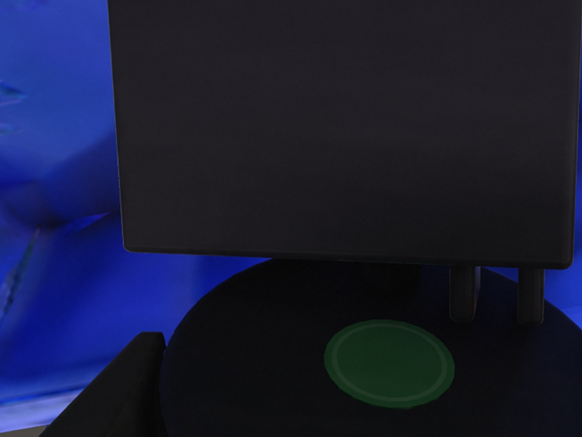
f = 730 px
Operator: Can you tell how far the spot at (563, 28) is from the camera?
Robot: Close to 7.7 centimeters.
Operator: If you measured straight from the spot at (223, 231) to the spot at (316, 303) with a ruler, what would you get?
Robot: Around 1.6 centimeters, point to point.
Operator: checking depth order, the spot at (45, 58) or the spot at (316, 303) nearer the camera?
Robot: The spot at (316, 303) is in front.
